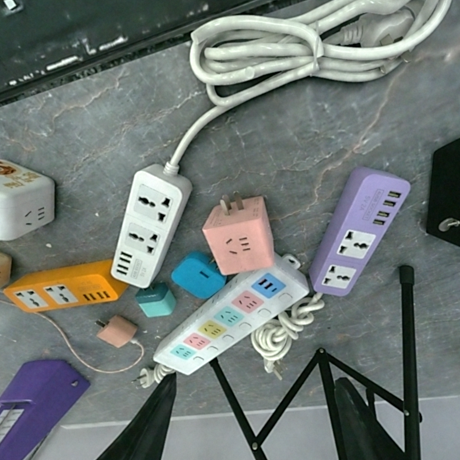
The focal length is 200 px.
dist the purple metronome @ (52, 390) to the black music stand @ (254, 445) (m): 0.420
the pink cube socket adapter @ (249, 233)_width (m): 0.068
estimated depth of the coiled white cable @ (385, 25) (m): 0.141
